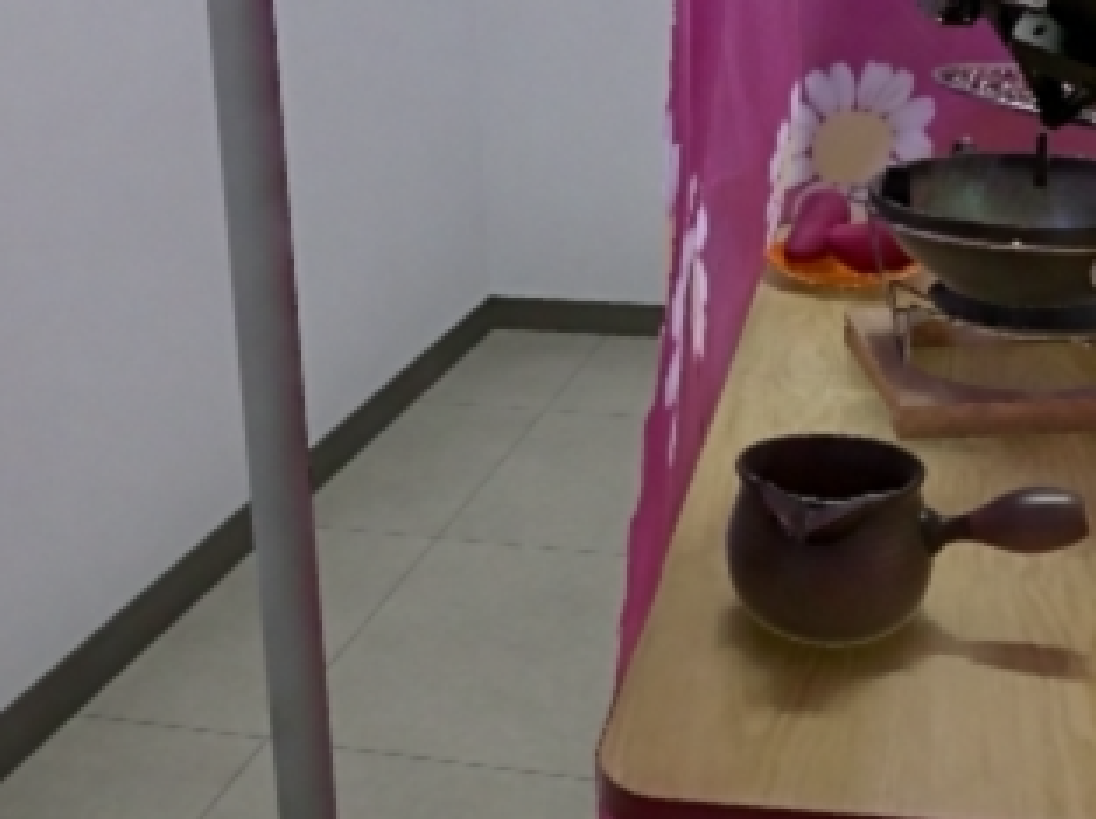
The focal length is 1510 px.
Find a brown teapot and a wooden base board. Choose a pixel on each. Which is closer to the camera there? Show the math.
Brown teapot: pixel (817, 547), depth ~ 74.1 cm
Wooden base board: pixel (912, 407), depth ~ 102.2 cm
Depths: 74.1 < 102.2
Closer to the camera: brown teapot
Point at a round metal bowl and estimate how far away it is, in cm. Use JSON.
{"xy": [1087, 246], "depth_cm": 98.5}
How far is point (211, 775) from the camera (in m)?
1.92
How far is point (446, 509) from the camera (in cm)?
267.0
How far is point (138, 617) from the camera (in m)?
2.20
